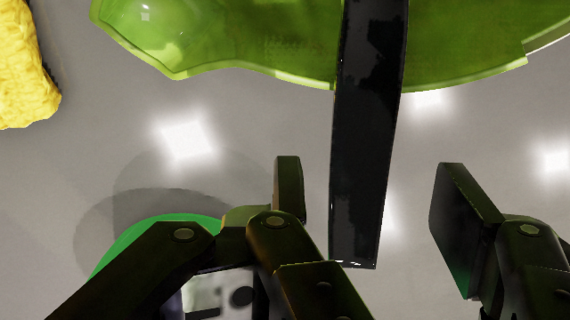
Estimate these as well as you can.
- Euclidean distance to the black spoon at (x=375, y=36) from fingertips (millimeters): 44
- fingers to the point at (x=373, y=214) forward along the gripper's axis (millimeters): 11
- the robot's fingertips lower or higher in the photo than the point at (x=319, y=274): higher
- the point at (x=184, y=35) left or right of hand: left
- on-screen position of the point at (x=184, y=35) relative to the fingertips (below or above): above
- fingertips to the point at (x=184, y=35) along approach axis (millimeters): 35
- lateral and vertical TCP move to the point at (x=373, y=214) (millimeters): right: 5, then down: 15
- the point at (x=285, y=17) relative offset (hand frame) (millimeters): left: 22, then up: 40, then forward: 50
